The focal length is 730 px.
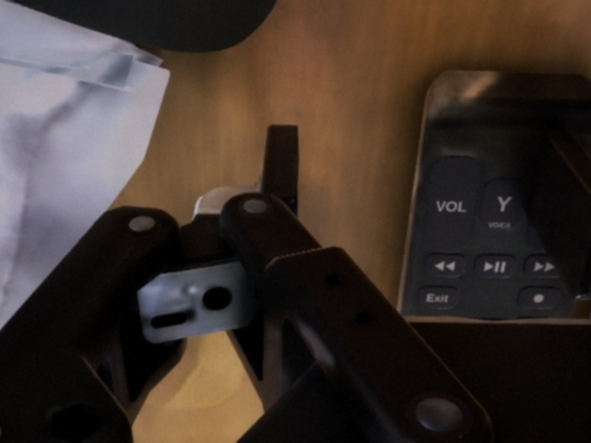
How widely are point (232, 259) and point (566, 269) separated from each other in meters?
0.071

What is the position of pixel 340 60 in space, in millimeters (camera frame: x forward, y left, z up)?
(173, -11, 38)

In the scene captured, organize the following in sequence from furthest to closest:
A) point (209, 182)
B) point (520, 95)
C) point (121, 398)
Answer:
point (209, 182)
point (520, 95)
point (121, 398)

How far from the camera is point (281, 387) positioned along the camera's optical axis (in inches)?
4.21

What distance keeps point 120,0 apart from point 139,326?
0.177 feet

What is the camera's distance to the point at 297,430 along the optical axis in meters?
0.083

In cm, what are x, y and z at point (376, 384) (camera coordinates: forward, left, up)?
(7.9, -0.9, -1.8)

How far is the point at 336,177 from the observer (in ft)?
0.618

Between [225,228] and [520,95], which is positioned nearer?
[225,228]

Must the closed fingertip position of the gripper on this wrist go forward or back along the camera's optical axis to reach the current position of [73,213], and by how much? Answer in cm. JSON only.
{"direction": "forward", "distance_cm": 2.0}

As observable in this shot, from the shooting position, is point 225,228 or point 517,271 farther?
point 517,271

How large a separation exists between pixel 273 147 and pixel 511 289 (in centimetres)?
7.5

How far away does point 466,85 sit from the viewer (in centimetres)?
16.7

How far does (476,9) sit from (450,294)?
69mm

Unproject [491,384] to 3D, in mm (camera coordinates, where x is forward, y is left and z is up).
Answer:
(90, -24, -20)

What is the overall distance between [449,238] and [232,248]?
0.075 metres

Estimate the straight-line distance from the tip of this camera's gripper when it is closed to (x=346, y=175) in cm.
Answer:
2.2

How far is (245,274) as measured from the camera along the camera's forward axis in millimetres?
122

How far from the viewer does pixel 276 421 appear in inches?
3.31

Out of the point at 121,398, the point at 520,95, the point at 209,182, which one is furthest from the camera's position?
the point at 209,182

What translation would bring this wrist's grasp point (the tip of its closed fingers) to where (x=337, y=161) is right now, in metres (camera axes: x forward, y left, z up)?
(0.014, 0.017, 0.000)

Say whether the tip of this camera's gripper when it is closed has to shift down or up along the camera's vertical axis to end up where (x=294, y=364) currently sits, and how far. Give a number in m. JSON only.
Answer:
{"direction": "down", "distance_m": 0.036}

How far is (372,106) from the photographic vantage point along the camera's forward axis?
0.586ft

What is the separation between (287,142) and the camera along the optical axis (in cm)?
15.2

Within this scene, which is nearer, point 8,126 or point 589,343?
point 589,343

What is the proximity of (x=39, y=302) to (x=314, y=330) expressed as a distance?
38mm

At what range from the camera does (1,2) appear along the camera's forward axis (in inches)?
6.19
